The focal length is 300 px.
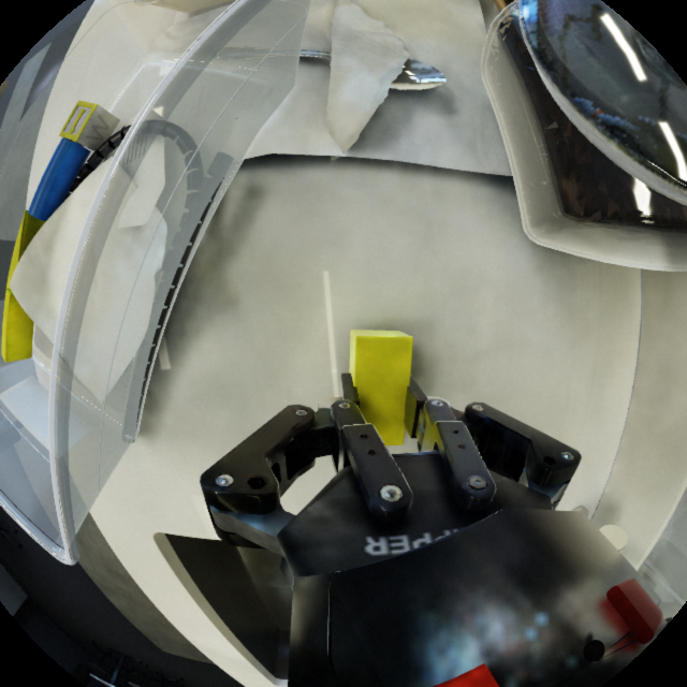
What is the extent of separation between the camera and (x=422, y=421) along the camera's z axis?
0.130m

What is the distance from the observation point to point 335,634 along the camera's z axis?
3.0 centimetres

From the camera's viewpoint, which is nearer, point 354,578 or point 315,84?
point 354,578

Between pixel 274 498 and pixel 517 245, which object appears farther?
pixel 517 245

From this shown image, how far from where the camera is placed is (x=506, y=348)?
0.184 metres

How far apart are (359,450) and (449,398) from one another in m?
0.121

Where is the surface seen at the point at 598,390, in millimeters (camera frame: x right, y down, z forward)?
(234, 43, 198)

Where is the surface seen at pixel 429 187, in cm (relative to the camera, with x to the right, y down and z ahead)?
(5.4, -9.8, 16.3)

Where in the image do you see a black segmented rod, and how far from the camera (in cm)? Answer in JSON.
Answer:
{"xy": [184, 263], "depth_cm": 14.4}

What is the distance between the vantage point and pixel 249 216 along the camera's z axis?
160 millimetres

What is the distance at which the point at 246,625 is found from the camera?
325 mm

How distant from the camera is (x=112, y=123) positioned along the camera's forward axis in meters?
0.125

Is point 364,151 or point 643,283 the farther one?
point 643,283

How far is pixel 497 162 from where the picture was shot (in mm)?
150

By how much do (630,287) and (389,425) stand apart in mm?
269

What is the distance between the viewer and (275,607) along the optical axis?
1.438 feet

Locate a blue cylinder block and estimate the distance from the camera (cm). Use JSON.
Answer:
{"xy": [50, 194], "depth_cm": 11.5}

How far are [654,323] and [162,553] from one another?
21.25 inches

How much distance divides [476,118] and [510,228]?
83mm
